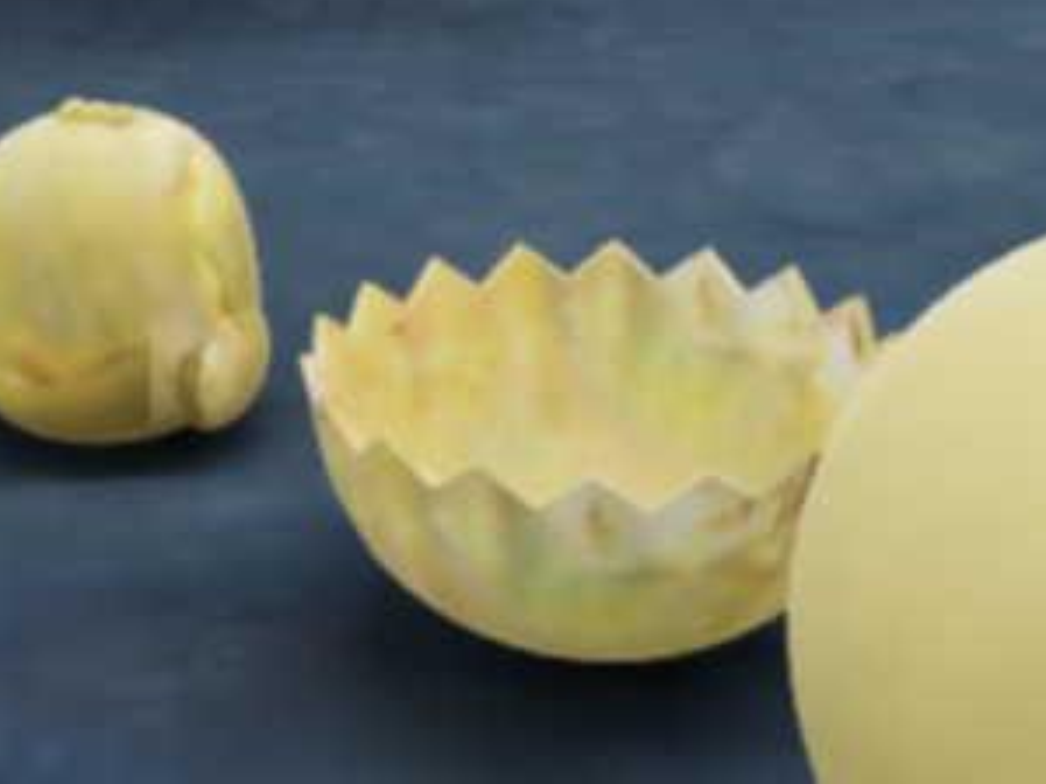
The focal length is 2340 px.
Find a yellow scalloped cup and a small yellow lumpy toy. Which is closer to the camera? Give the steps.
Yellow scalloped cup: pixel (683, 502), depth ≈ 16.3 cm
Small yellow lumpy toy: pixel (110, 292), depth ≈ 21.5 cm
Depths: 16.3 < 21.5
Closer: yellow scalloped cup
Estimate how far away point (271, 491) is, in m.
0.215
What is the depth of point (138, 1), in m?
0.392
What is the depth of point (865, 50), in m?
0.353
